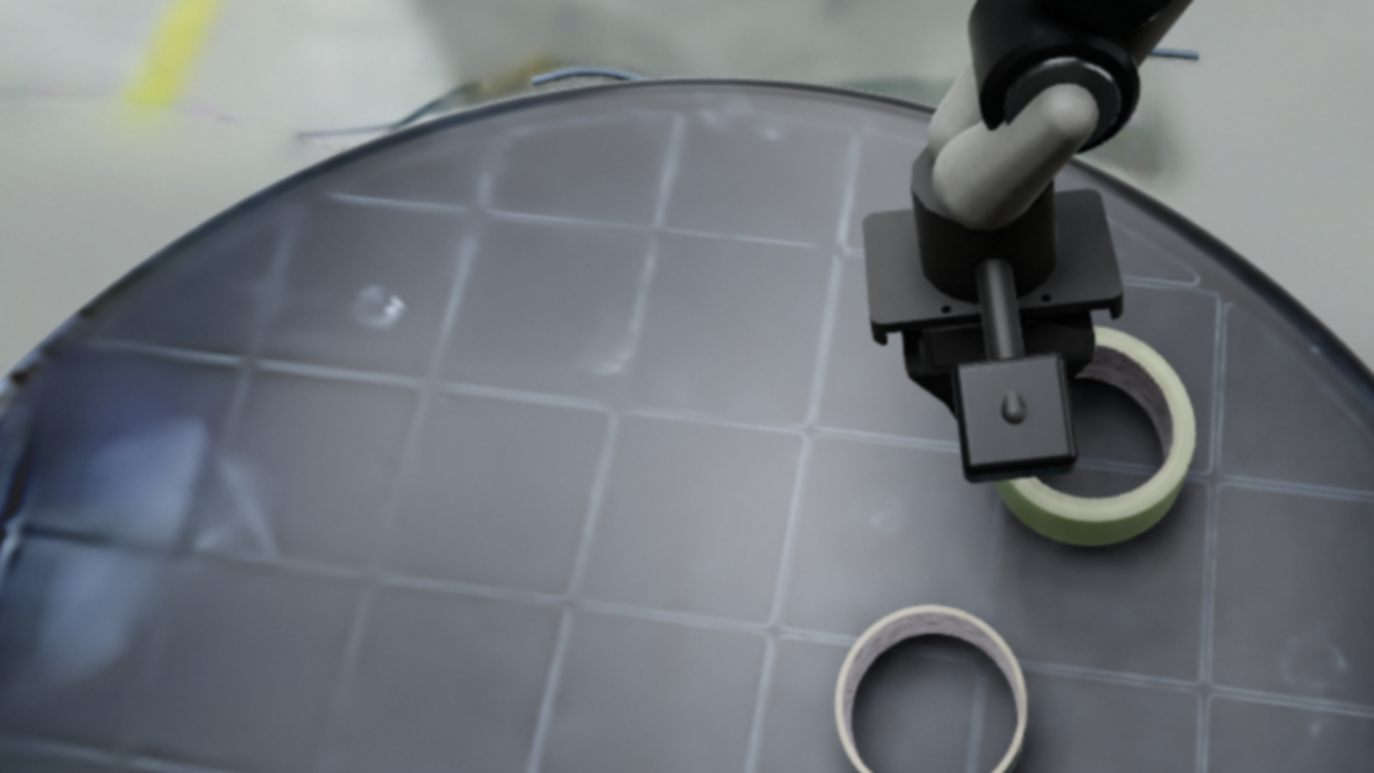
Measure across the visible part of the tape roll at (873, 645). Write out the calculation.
Physical size ~ 8.5 cm
Opposite edges: (835, 710), (1026, 710)
Apparent size = 1026 - 835 = 191 px
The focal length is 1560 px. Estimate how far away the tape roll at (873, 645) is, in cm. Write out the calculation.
Distance from the camera = focal length * physical size / apparent size = 1560 * 8.5 / 191 = 69.4 cm
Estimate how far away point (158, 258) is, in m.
0.883
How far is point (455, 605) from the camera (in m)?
0.777
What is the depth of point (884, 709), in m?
0.738
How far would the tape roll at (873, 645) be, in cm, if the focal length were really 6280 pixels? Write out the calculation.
Distance from the camera = focal length * physical size / apparent size = 6280 * 8.5 / 191 = 279.5 cm
